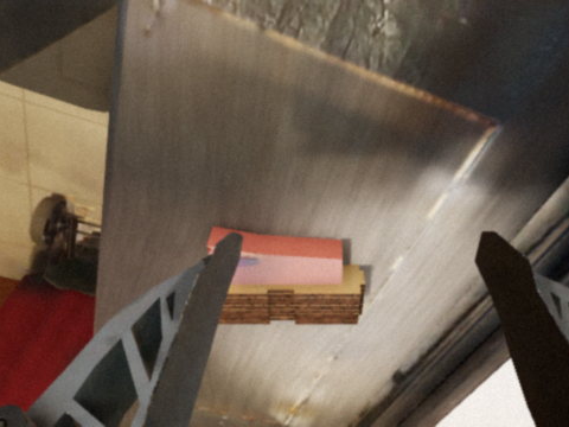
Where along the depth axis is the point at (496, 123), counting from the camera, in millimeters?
177 mm

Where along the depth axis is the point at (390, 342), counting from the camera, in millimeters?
278 mm

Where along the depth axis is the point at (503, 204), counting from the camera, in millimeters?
203 mm

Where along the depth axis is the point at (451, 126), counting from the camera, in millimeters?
180 mm

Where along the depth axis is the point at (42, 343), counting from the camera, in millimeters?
1216 mm

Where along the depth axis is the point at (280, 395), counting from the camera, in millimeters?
328 mm

